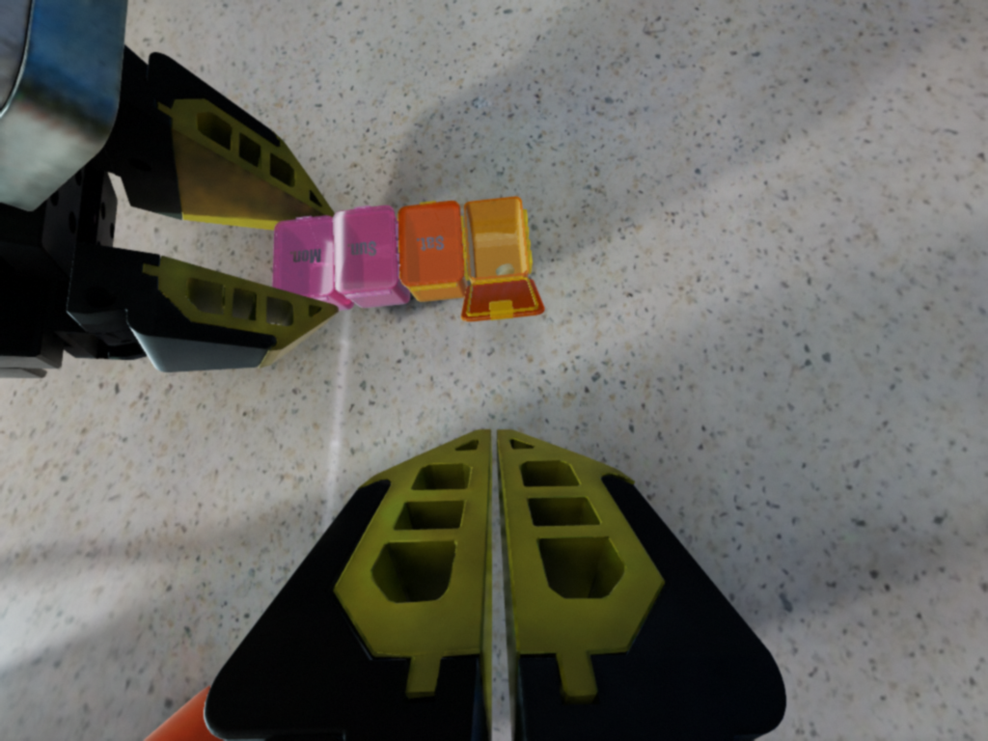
(1) sideways move needed to align with the spot at (434, 446) in centimeters?
Solution: 2.7 left
(2) Robot, how far are your fingertips from the spot at (878, 146) in centimeters?
Solution: 24.8
(3) Would you say the spot at (679, 367) is less than 18 cm from the gripper's fingertips? (yes/no)
Solution: Yes
(4) After going 6 cm forward, am I still short of the spot at (434, 446)? (yes/no)
Solution: No
